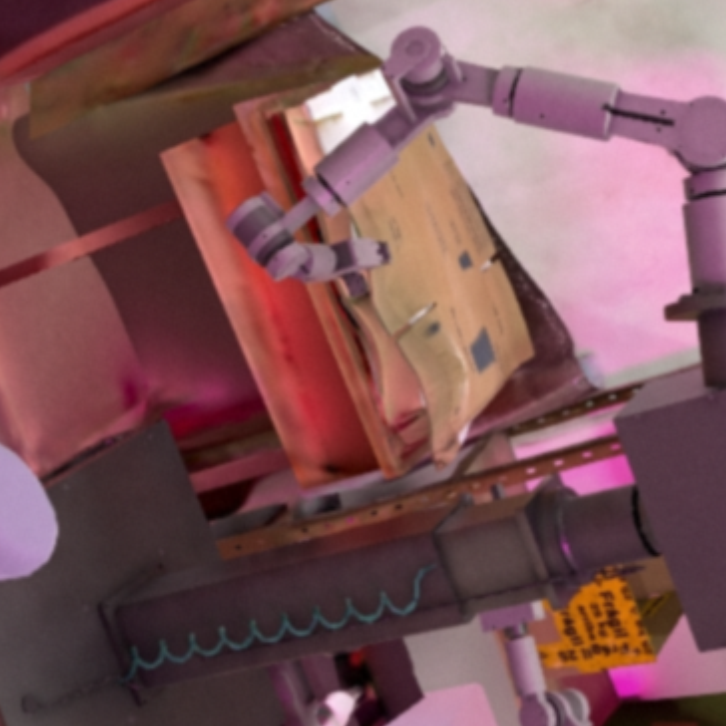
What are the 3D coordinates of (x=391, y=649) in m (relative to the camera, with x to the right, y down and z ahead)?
(0.058, 0.579, 3.228)

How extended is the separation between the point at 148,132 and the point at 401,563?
127.6 centimetres

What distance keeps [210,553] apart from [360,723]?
2.065 feet

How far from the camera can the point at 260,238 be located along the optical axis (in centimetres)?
207.3

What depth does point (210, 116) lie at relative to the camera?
120.47 inches

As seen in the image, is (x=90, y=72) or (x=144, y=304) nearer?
(x=90, y=72)

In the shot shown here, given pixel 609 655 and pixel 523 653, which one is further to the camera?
pixel 609 655

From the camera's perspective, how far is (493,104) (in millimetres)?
2003

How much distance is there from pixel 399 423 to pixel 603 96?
2.547ft

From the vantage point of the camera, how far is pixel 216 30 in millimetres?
2948

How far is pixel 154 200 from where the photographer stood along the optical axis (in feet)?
10.52

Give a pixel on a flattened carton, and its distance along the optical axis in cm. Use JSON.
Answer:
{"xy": [439, 210], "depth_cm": 267.8}

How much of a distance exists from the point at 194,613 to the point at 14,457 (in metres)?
0.76

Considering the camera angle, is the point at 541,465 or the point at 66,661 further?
the point at 541,465

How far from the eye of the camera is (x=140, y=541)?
2548 mm

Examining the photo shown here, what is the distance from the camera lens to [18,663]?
2248 mm

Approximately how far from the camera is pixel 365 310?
2.53m

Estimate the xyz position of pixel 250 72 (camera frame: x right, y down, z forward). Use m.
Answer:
(-0.211, -0.543, 2.961)
